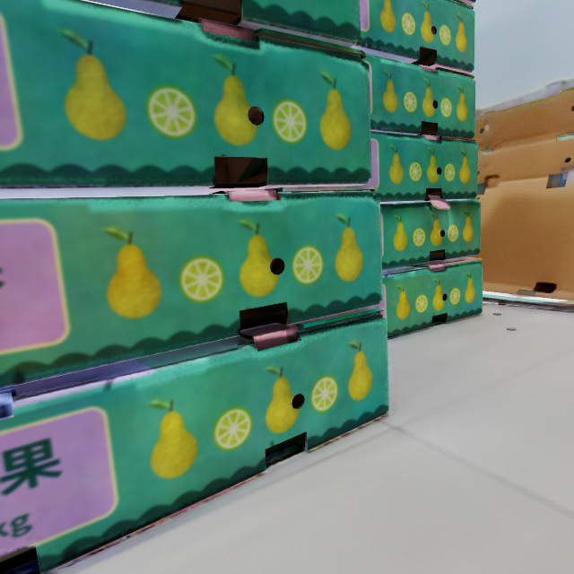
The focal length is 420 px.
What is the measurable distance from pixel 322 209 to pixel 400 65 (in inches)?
14.88

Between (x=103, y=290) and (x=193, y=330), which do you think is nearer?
(x=103, y=290)

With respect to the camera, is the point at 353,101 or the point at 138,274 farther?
the point at 353,101

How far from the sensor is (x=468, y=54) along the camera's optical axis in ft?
2.08

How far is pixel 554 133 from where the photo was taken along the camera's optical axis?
2.844 feet

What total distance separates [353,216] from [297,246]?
0.184 ft

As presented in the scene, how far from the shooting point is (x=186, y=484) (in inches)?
10.00

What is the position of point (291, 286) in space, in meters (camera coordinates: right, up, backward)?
(0.003, 0.000, -0.287)

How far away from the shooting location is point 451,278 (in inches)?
25.80

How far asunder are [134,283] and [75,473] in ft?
0.34

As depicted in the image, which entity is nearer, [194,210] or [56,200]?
[56,200]

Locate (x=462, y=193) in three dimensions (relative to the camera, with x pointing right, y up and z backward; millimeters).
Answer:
(278, 149, -660)

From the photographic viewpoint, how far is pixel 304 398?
30.5 cm

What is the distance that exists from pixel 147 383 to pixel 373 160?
1.407 feet

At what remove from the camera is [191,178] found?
0.24 meters

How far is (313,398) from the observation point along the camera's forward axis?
1.016 ft

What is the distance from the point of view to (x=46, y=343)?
0.21 m

